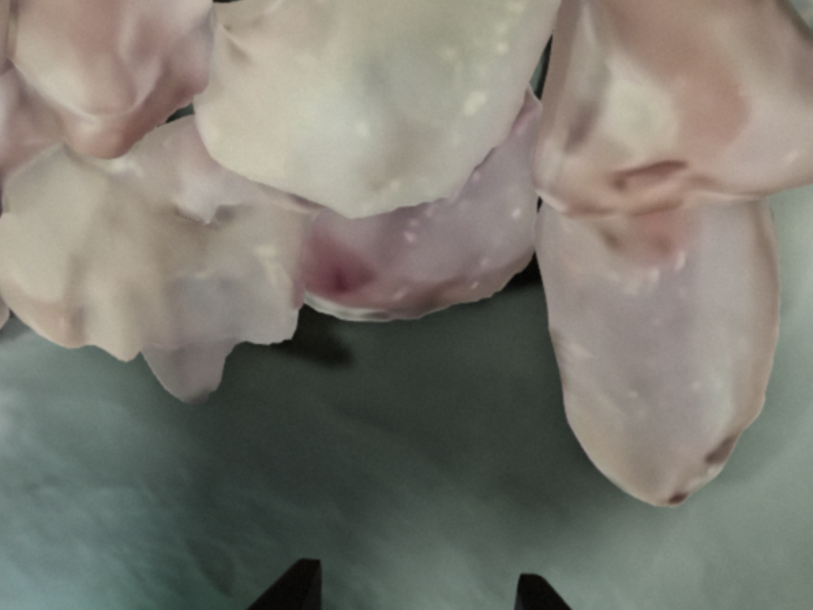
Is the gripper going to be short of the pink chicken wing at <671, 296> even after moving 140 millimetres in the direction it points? No.
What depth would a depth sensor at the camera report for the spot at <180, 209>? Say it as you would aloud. One hundred ninety-one millimetres.
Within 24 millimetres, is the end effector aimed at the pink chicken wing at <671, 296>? No.
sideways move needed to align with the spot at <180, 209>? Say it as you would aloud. Left: fifty-eight millimetres.
